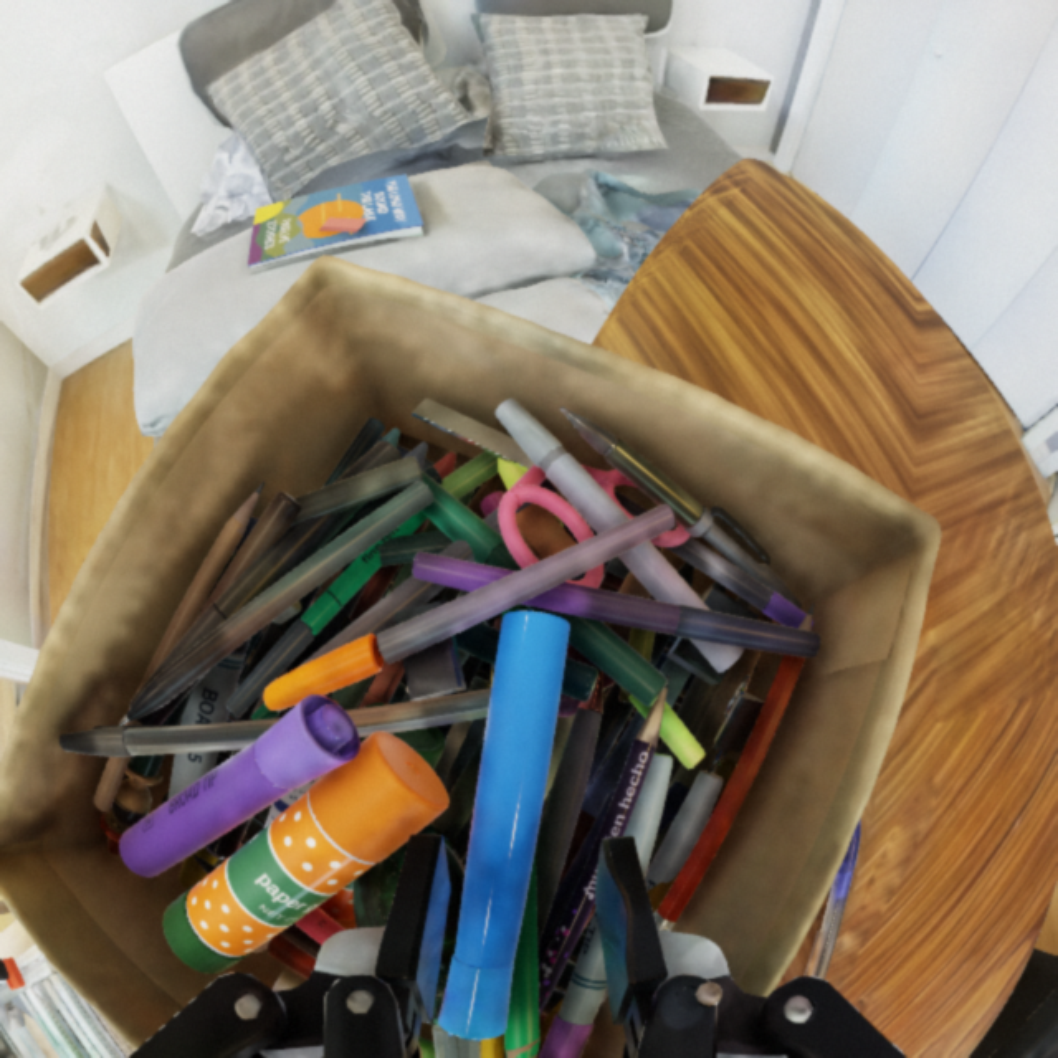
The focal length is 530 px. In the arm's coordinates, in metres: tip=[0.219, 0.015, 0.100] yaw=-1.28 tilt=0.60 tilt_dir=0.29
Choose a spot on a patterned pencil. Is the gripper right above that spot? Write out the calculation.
Patterned pencil: at (615, 822)
Going straight down, the gripper lands at: (523, 854)
Error right in the image ≈ 0.025 m
Error up in the image ≈ 0.004 m
Image right, in the arm's axes = (cos(yaw), sin(yaw)) = (cos(-1.28), sin(-1.28)) = (0.287, -0.958)
Image up, in the arm's axes = (-sin(yaw), cos(yaw)) = (0.958, 0.287)
Move = error right × image right + error up × image up = 0.025 × (0.287, -0.958) + 0.004 × (0.958, 0.287) = (0.011, -0.023) m
New position = tip + move = (0.219, 0.015) + (0.011, -0.023) = (0.230, -0.008) m
Distance to move = √(0.011² + (-0.023)²) = 0.025 m
Lined up (within 0.02 m)? 0.025 ≥ 0.02, so no
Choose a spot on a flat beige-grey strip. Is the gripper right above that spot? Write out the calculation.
Flat beige-grey strip: at (448, 420)
Going straight down, the gripper lands at: (523, 854)
Error right in the image ≈ -0.028 m
Error up in the image ≈ 0.138 m
Image right, in the arm's axes = (cos(yaw), sin(yaw)) = (cos(-1.28), sin(-1.28)) = (0.287, -0.958)
Image up, in the arm's axes = (-sin(yaw), cos(yaw)) = (0.958, 0.287)
Move = error right × image right + error up × image up = -0.028 × (0.287, -0.958) + 0.138 × (0.958, 0.287) = (0.124, 0.066) m
New position = tip + move = (0.219, 0.015) + (0.124, 0.066) = (0.343, 0.081) m
Distance to move = √(0.124² + 0.066²) = 0.140 m
Lined up (within 0.02 m)? 0.140 ≥ 0.02, so no
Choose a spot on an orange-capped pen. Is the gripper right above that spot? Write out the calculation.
Orange-capped pen: at (528, 579)
Going straight down, the gripper lands at: (523, 854)
Error right in the image ≈ 0.001 m
Error up in the image ≈ 0.070 m
Image right, in the arm's axes = (cos(yaw), sin(yaw)) = (cos(-1.28), sin(-1.28)) = (0.287, -0.958)
Image up, in the arm's axes = (-sin(yaw), cos(yaw)) = (0.958, 0.287)
Move = error right × image right + error up × image up = 0.001 × (0.287, -0.958) + 0.070 × (0.958, 0.287) = (0.067, 0.019) m
New position = tip + move = (0.219, 0.015) + (0.067, 0.019) = (0.286, 0.034) m
Distance to move = √(0.067² + 0.019²) = 0.070 m
Lined up (within 0.02 m)? 0.070 ≥ 0.02, so no
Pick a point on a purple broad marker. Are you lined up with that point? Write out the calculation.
Purple broad marker: at (217, 804)
Going straight down, the gripper lands at: (523, 854)
Error right in the image ≈ -0.082 m
Error up in the image ≈ 0.005 m
Image right, in the arm's axes = (cos(yaw), sin(yaw)) = (cos(-1.28), sin(-1.28)) = (0.287, -0.958)
Image up, in the arm's axes = (-sin(yaw), cos(yaw)) = (0.958, 0.287)
Move = error right × image right + error up × image up = -0.082 × (0.287, -0.958) + 0.005 × (0.958, 0.287) = (-0.019, 0.080) m
New position = tip + move = (0.219, 0.015) + (-0.019, 0.080) = (0.200, 0.095) m
Distance to move = √((-0.019)² + 0.080²) = 0.082 m
Lined up (within 0.02 m)? 0.082 ≥ 0.02, so no
